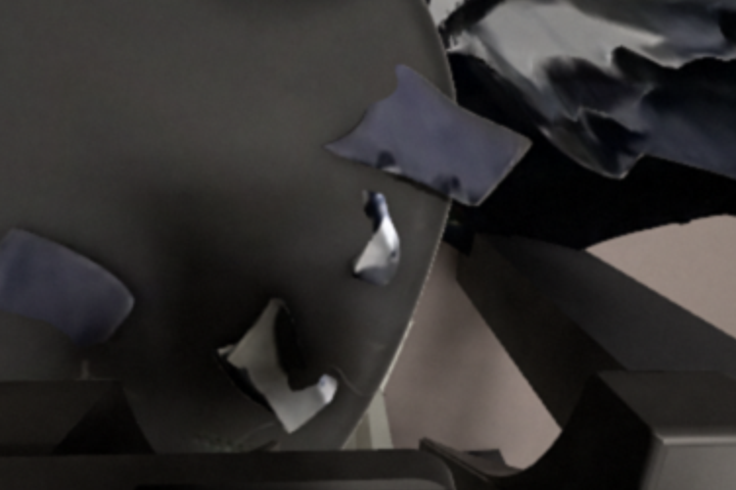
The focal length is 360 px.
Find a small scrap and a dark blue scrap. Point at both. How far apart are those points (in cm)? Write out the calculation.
Small scrap: at (378, 269), depth ≈ 20.3 cm
Dark blue scrap: at (429, 138), depth ≈ 18.5 cm
Gap across the image ≈ 7.4 cm
Depth gap = 20.3 − 18.5 = 1.8 cm
Distance = √(gap across the image² + depth gap²) = √(7.4² + 1.8²) = 7.6 cm
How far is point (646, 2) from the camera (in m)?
0.192
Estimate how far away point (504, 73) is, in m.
0.293
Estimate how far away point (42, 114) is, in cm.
18.7
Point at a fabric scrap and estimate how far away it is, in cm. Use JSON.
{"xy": [253, 375], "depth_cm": 21.2}
